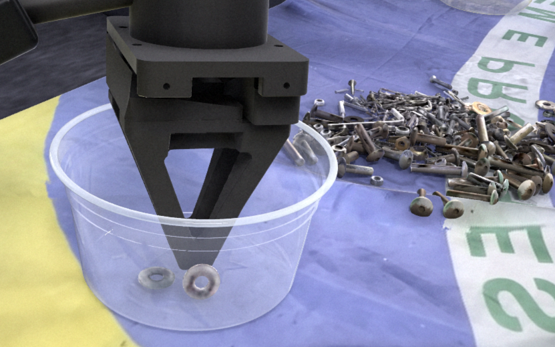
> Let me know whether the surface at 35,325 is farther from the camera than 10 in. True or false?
True.
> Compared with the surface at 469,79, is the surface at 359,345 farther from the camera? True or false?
False.
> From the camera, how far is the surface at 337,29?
29.4 in.
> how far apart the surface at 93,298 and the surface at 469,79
15.6 in.
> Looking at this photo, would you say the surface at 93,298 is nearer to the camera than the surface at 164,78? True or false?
False.
